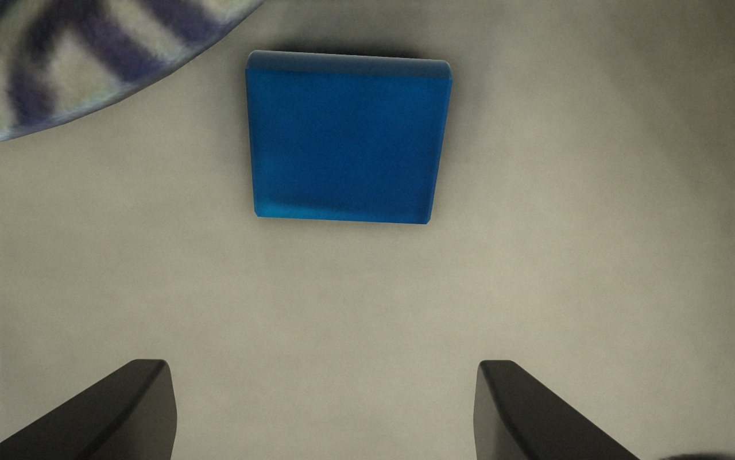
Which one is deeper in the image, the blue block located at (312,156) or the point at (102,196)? Of the point at (102,196) and the blue block located at (312,156), the more remote from the camera is the point at (102,196).
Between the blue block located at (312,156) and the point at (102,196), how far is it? The direct distance between the point at (102,196) and the blue block located at (312,156) works out to 4.5cm.
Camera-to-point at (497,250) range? The range from the camera to the point at (497,250) is 15.0cm.
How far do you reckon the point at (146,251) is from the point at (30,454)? The distance of the point at (146,251) from the point at (30,454) is about 8.3cm.
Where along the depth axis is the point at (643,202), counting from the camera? The camera sees the point at (643,202) at a depth of 14.4cm.
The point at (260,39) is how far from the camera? Seen from the camera, the point at (260,39) lies at a depth of 12.5cm.
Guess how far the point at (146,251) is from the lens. The point at (146,251) lies at roughly 15.0cm from the camera.
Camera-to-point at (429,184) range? The point at (429,184) sits 12.5cm from the camera.
